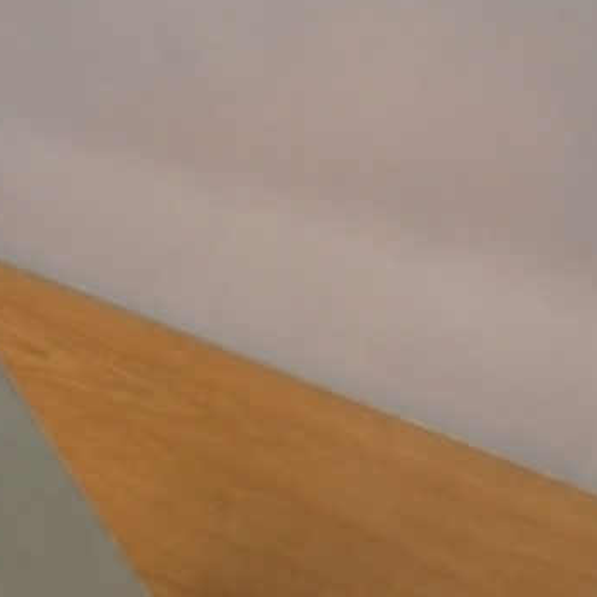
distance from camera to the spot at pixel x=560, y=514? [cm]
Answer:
42.8 cm
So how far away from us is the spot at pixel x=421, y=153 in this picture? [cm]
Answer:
43.4 cm
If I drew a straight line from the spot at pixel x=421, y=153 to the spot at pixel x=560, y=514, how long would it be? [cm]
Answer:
18.8 cm
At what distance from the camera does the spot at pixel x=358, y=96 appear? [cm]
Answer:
44.3 cm
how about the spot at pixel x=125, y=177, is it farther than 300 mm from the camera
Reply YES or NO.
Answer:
YES
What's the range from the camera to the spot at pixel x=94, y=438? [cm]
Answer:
49.3 cm
